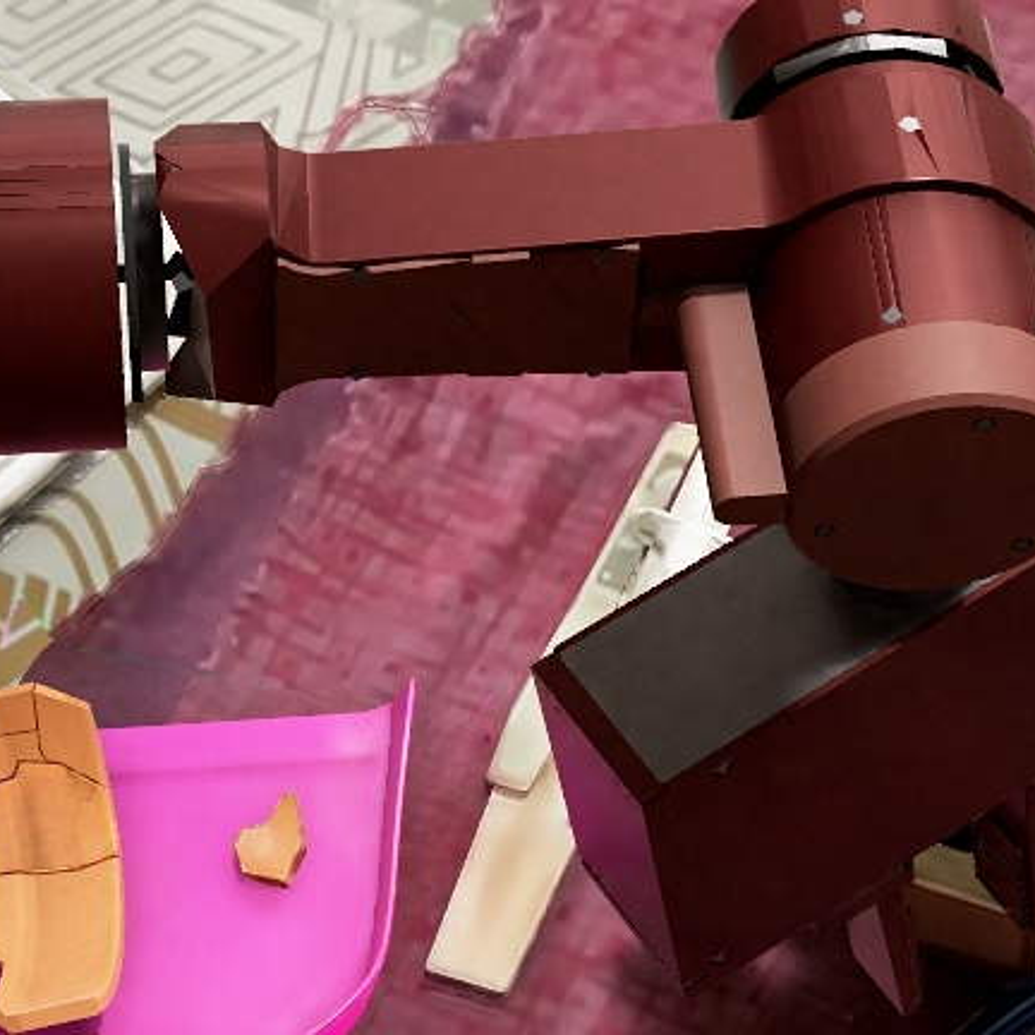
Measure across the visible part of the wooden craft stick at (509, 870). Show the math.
Real span ≈ 2.6 cm
Opposite edges: (467, 854), (557, 889)
Apparent span = sqrt((557 - 467)^2 + (889 - 854)^2) = 97 px
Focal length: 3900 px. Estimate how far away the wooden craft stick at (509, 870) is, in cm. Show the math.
Distance from the camera = focal length * real span / apparent span = 3900 * 2.6 / 97 = 104.5 cm
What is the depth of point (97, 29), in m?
1.196
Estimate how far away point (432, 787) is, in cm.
105.0
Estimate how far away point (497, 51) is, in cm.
118.7
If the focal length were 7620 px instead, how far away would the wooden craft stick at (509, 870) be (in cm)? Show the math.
Distance from the camera = focal length * real span / apparent span = 7620 * 2.6 / 97 = 204.2 cm
